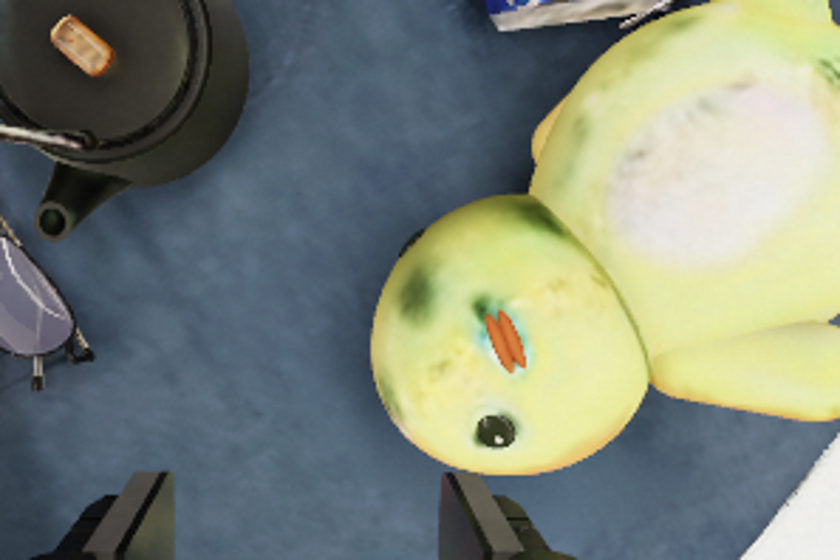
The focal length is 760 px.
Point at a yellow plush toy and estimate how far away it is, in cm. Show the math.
Position in the image: (510, 366)
Endpoints: (548, 115), (838, 418)
Apparent size = sqrt((838 - 548)^2 + (418 - 115)^2) = 419 px
Real size ≈ 13.6 cm
Depth = focal length * real size / apparent size = 760 * 13.6 / 419 = 24.7 cm
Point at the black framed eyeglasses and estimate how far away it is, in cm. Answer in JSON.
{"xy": [1, 270], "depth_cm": 29.5}
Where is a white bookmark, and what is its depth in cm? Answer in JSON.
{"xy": [827, 558], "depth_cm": 35.8}
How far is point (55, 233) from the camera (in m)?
0.269
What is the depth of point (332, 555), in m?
0.345
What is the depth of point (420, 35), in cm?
30.9
